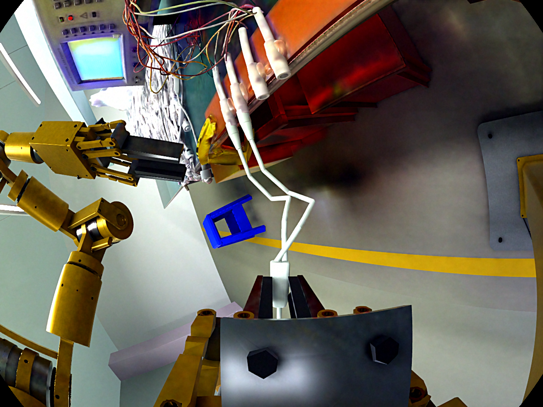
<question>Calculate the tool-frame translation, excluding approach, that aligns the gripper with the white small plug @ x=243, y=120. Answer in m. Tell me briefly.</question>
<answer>Go 0.035 m left and 0.152 m up.</answer>
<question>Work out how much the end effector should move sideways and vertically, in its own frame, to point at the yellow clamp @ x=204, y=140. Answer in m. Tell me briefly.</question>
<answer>Move the gripper 0.106 m left and 0.162 m up.</answer>
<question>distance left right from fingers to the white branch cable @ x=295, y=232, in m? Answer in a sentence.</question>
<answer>The horizontal offset in the image from the tool tip to the white branch cable @ x=295, y=232 is 0.014 m right.</answer>
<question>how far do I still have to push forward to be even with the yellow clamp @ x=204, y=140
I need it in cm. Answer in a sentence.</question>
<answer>The axial distance from the jaws to the yellow clamp @ x=204, y=140 is 13.9 cm.</answer>
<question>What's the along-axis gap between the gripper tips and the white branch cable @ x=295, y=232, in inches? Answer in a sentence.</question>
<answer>Looking down the gripper's axis, the fingertips are behind the white branch cable @ x=295, y=232 by 0.6 in.</answer>
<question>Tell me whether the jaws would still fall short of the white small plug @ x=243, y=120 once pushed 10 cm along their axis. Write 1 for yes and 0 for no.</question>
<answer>0</answer>
